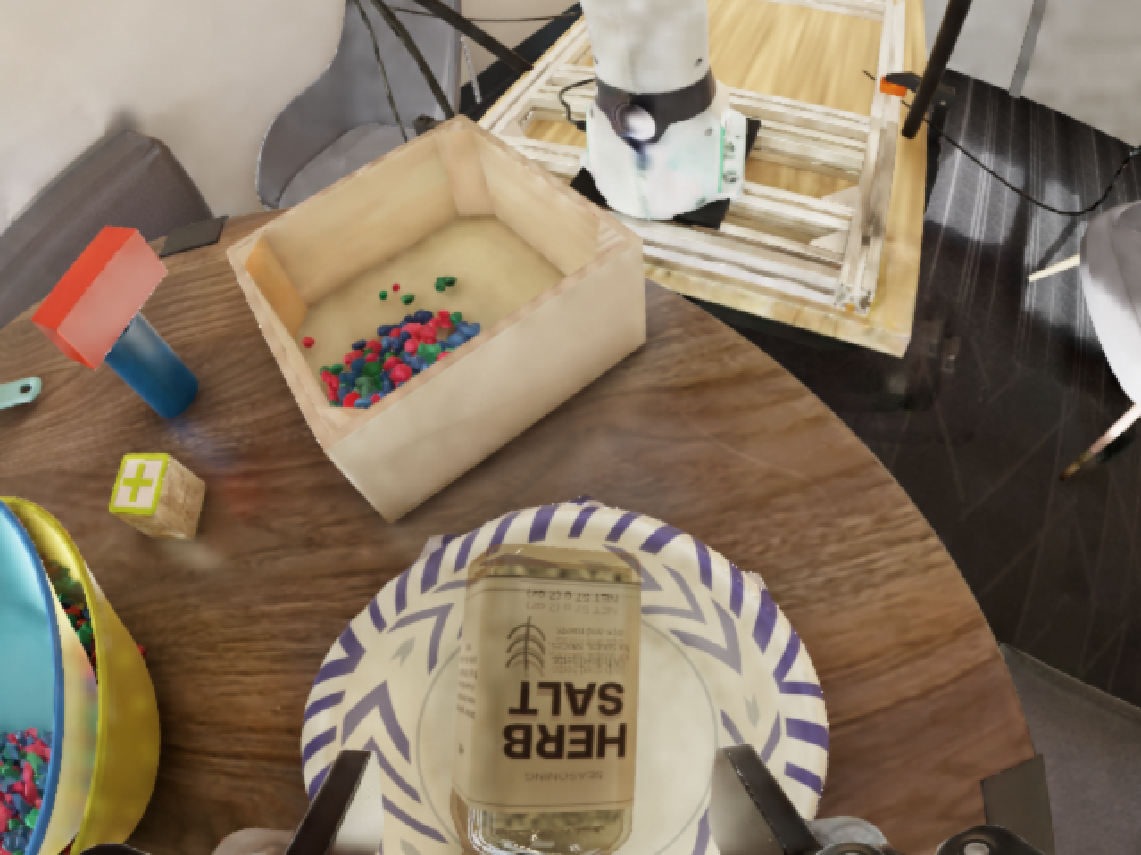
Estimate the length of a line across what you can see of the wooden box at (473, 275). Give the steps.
True span: about 13.2 cm
Edges: (294, 396), (588, 199)
Span in pixels = sqrt((588 - 294)^2 + (396 - 199)^2) = 354 px
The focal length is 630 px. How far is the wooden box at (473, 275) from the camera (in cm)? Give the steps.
Distance from the camera = focal length * true span / span in pixels = 630 * 13.2 / 354 = 23.5 cm
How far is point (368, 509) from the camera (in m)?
0.245
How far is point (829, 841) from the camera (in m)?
0.067
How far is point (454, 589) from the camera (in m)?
0.189
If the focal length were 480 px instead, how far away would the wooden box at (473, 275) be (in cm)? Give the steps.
Distance from the camera = focal length * true span / span in pixels = 480 * 13.2 / 354 = 17.9 cm
